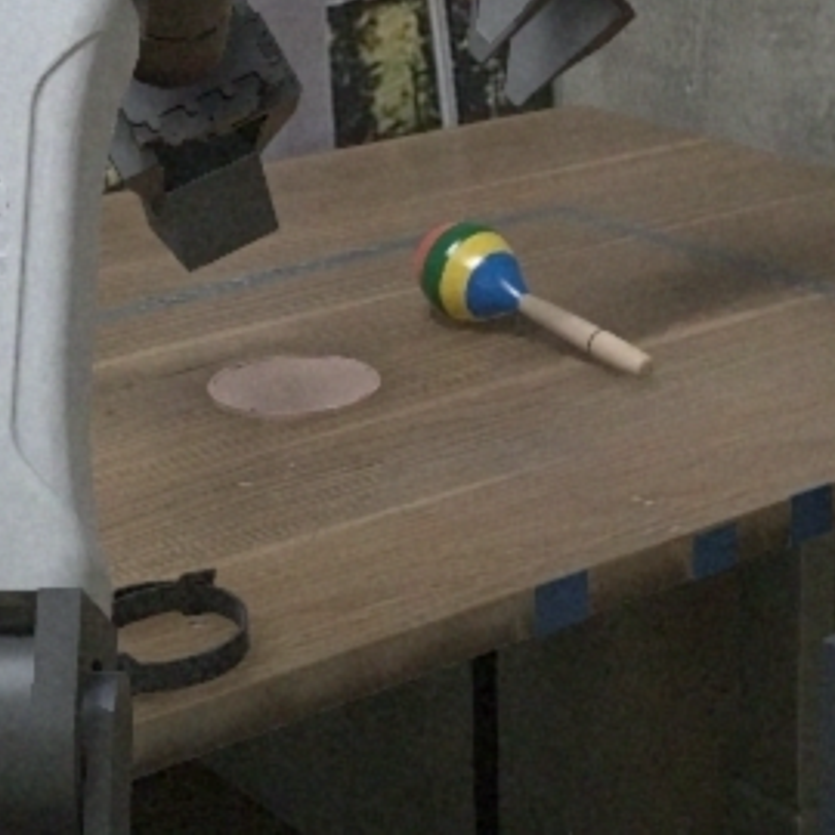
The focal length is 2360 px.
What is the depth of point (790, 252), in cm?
153.7
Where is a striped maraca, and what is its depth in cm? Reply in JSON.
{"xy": [480, 279], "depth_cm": 137.3}
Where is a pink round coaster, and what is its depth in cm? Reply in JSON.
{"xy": [298, 378], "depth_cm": 130.3}
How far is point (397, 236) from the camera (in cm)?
159.0
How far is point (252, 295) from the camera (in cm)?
146.8
